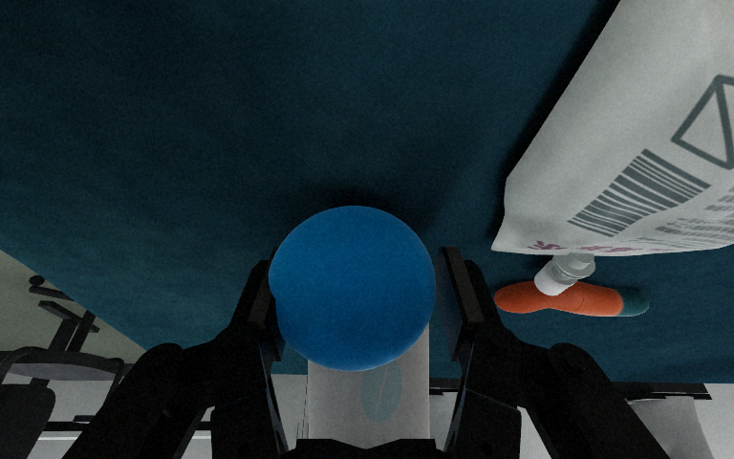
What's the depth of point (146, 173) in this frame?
11.5cm
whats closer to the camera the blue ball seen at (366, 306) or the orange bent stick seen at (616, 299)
the blue ball
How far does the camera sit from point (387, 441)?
12.6cm
